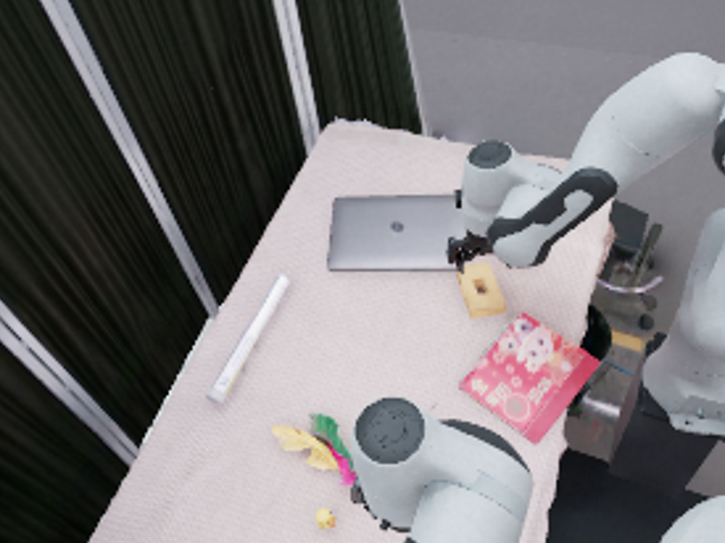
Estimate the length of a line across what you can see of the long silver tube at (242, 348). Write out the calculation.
Physical size ~ 32.4 cm
Edges: (212, 402), (286, 274)
Size in pixels = sqrt((286 - 212)**2 + (402 - 274)**2) = 148 px
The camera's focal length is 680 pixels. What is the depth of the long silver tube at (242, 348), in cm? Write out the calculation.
Distance = focal length * physical size / size in pixels = 680 * 32.4 / 148 = 148.9 cm
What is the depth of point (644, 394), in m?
1.249
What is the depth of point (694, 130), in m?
0.835
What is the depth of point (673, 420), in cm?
120.4
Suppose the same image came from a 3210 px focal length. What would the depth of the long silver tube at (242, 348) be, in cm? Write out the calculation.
Distance = focal length * physical size / size in pixels = 3210 * 32.4 / 148 = 702.7 cm
